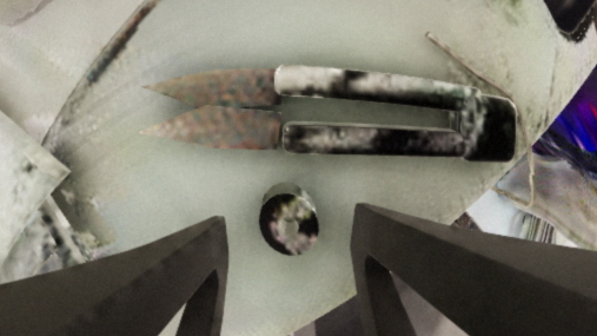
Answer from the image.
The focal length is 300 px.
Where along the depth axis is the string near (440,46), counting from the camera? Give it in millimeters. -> 70 millimeters.
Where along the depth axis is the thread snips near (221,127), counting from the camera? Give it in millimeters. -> 73 millimeters.
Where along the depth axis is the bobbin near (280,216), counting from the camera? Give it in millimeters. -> 76 millimeters.
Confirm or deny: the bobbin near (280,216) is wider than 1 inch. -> No.
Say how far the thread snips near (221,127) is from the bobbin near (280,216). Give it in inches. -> 1 inch.
